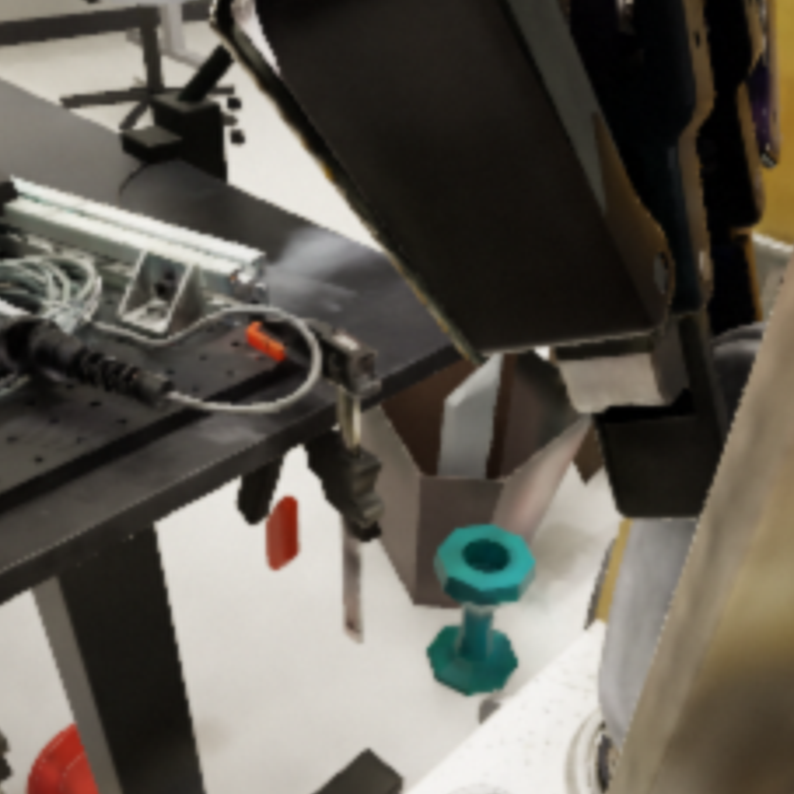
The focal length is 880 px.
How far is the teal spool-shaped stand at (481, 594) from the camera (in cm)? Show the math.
Real size ≈ 24.9 cm
Edge pixels: (474, 696), (487, 525)
Apparent size = √((487 − 474)² + (696 − 525)²) = 171 px
Distance = focal length × real size / apparent size = 880 × 24.9 / 171 = 128.1 cm
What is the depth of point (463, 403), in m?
1.162
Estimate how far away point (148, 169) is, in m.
0.818
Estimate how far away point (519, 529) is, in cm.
138.4
